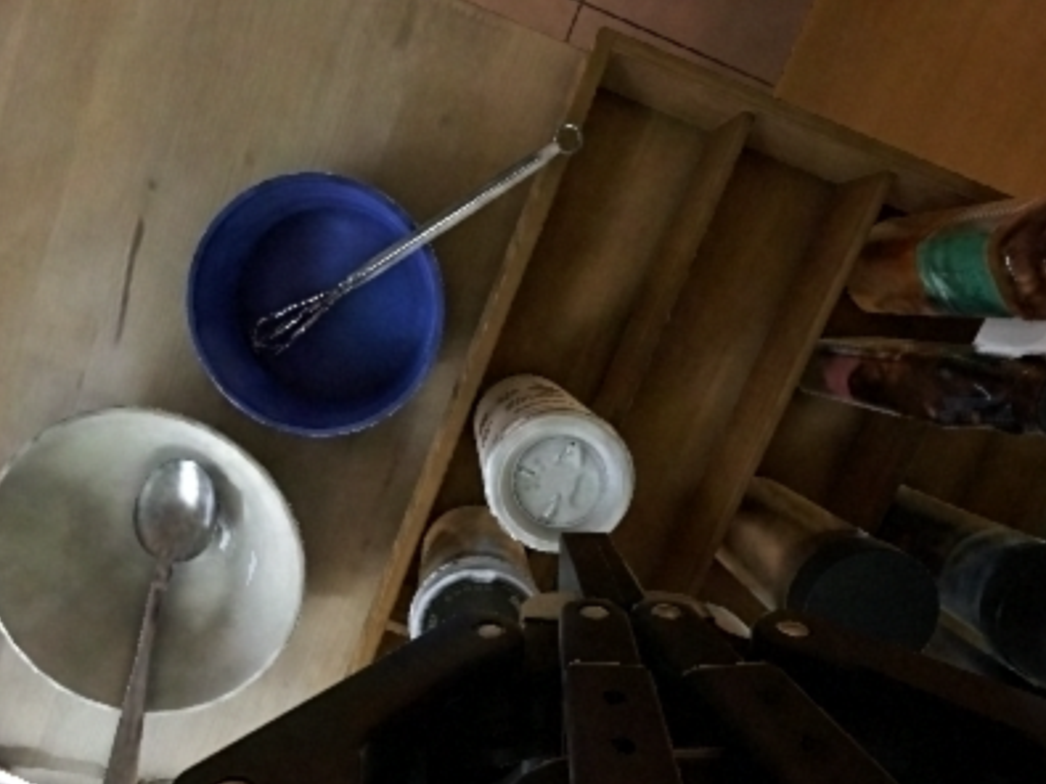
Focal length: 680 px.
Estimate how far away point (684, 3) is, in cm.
115.7
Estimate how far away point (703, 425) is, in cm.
33.3
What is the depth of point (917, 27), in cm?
116.5
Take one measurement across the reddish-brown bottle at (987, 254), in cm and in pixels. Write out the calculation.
Actual span ≈ 4.3 cm
Endpoints: (979, 204), (998, 317)
Apparent span = sqrt((998 - 979)^2 + (317 - 204)^2) = 115 px
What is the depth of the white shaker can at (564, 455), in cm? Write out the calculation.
Actual span ≈ 4.7 cm
Endpoints: (482, 472), (624, 444)
Apparent span = sqrt((624 - 482)^2 + (472 - 444)^2) = 145 px
Depth = focal length * actual span / apparent span = 680 * 4.7 / 145 = 22.0 cm
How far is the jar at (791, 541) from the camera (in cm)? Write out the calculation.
Actual span ≈ 4.6 cm
Endpoints: (759, 598), (813, 503)
Apparent span = sqrt((813 - 759)^2 + (598 - 503)^2) = 109 px
Depth = focal length * actual span / apparent span = 680 * 4.6 / 109 = 28.7 cm
